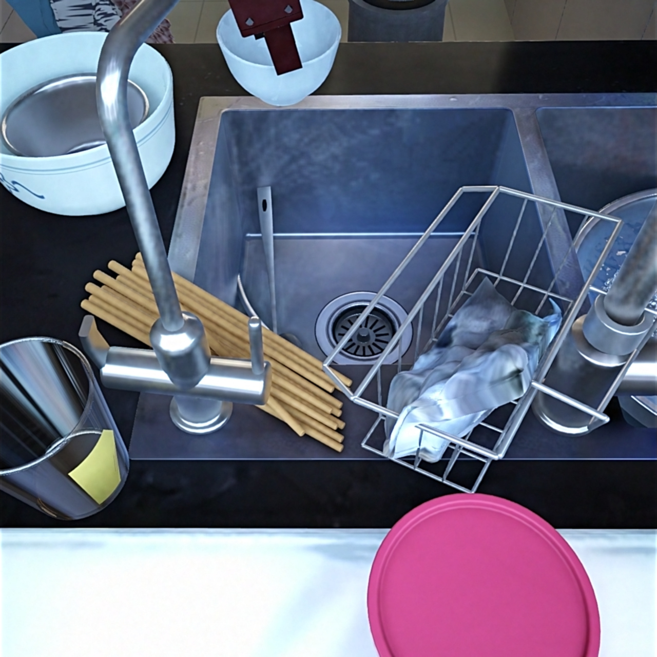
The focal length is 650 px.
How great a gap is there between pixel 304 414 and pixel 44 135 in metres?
0.379

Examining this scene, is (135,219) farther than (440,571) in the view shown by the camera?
Yes

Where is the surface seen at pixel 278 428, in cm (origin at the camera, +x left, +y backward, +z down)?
(3.6, -47.0, 7.2)

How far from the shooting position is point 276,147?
728 mm

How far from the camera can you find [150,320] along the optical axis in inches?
20.23

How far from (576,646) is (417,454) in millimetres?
157

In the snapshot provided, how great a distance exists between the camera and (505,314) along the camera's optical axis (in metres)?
0.454

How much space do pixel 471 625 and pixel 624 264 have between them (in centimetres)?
20.9

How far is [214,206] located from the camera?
64.4 cm

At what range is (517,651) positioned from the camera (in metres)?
0.246

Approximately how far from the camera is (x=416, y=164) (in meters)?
0.747

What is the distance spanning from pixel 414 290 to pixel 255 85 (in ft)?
1.033

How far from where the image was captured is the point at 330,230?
834 millimetres

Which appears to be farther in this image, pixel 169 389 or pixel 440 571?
pixel 169 389

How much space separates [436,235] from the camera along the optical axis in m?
0.836

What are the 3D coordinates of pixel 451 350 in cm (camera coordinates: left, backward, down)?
(-7.7, -40.8, 1.4)

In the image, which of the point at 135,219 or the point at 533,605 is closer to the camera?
the point at 533,605
